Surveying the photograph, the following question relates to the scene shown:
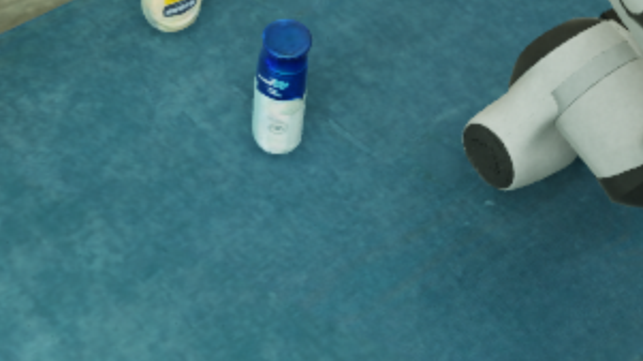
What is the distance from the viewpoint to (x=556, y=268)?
1.223m

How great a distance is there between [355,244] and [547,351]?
217 mm

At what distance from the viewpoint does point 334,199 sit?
123.7cm

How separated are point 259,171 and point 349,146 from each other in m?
0.104

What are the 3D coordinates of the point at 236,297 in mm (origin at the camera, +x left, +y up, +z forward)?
(85, -116, 1165)

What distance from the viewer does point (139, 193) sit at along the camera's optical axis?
1.216 metres

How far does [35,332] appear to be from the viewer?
1.123 m

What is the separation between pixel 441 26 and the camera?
4.514 ft

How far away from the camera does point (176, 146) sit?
1.251 meters

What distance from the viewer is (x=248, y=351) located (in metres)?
1.137

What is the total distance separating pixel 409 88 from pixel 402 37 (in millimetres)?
73

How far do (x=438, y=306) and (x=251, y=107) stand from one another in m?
0.300

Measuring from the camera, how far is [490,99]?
1328 mm

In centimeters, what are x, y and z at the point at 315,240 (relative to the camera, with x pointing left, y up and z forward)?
(0.7, -6.1, 120.9)
